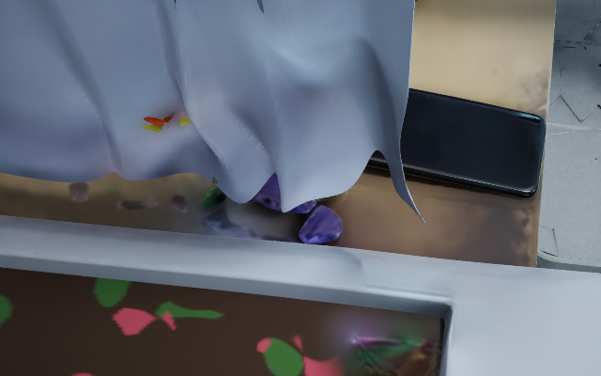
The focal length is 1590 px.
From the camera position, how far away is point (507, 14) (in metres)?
1.416

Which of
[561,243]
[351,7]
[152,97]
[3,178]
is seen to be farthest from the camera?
[561,243]

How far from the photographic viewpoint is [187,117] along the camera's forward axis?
1.270m

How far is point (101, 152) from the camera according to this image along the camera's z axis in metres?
1.297

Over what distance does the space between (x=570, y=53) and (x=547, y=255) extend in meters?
0.289

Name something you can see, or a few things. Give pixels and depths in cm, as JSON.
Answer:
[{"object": "dark green leaf", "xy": [217, 195], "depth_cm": 131.7}, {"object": "black phone", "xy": [468, 150], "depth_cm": 133.2}, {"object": "purple leaf", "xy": [329, 227], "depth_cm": 129.9}]

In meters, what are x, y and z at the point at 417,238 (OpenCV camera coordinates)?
(0.096, 0.041, 1.307)

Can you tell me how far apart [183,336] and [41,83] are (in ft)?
0.742

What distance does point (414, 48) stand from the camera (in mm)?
1400

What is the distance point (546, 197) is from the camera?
1.895 meters

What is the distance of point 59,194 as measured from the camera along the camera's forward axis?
52.48 inches

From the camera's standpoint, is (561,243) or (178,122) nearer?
(178,122)

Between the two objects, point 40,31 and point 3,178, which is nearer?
point 40,31

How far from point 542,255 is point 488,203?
1.818ft

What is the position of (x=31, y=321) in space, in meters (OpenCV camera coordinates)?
(-0.213, 0.105, 1.259)

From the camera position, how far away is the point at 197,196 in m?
1.329

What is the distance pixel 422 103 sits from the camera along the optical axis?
1.351 meters

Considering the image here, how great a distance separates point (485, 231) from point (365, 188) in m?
0.106
